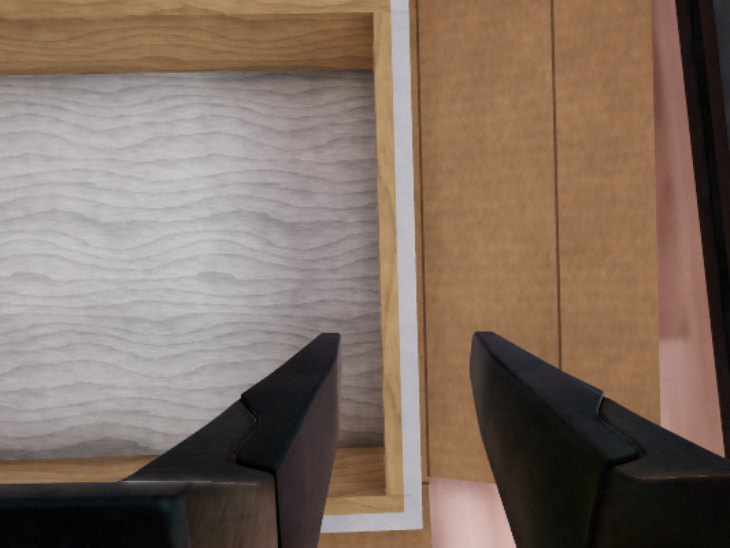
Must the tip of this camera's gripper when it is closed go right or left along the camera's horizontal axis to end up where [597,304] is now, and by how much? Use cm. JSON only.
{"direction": "right", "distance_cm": 6.7}

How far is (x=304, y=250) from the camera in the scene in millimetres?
178

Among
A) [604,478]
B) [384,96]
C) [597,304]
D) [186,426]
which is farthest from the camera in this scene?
[186,426]

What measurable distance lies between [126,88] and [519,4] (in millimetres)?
139

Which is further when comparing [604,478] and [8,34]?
[8,34]

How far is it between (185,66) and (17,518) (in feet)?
0.56

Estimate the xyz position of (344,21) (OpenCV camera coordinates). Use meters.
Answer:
(-0.006, -0.072, 0.143)

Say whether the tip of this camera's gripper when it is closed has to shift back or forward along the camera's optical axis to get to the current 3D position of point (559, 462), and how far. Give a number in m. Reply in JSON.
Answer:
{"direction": "back", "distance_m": 0.042}

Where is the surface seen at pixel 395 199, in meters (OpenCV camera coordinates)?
(0.009, -0.021, 0.139)

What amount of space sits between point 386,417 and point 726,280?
135 mm

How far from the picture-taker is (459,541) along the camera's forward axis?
7.23 inches

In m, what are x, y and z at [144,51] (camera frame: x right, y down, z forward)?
(-0.070, -0.071, 0.162)

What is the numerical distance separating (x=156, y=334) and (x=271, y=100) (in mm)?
92

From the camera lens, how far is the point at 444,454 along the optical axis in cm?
17.8

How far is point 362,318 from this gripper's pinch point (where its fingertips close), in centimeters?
7.0

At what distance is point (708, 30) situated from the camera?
164 mm

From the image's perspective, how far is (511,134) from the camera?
16.9 centimetres

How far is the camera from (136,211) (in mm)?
179

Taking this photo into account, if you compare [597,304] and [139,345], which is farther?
[139,345]

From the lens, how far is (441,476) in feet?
0.59

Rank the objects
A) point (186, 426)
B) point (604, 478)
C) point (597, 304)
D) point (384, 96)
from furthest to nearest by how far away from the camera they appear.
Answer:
point (186, 426)
point (597, 304)
point (384, 96)
point (604, 478)

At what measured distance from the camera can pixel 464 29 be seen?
6.85 inches

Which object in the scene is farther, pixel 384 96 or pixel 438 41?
pixel 438 41

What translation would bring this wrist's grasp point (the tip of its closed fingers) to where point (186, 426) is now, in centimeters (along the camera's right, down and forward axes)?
(-7.2, 3.5, 7.1)

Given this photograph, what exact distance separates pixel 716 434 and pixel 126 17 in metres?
0.24

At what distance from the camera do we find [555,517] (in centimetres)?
6.8

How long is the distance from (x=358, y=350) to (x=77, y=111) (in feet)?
0.42
